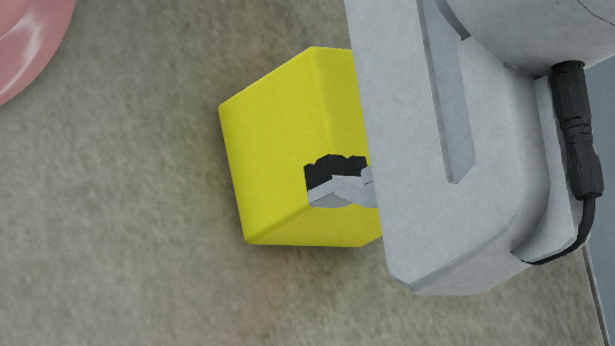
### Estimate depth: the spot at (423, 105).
101.3 centimeters

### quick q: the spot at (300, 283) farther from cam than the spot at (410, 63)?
yes

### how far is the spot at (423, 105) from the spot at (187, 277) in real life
16.8 centimeters

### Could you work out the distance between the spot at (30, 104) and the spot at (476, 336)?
22.1 centimeters

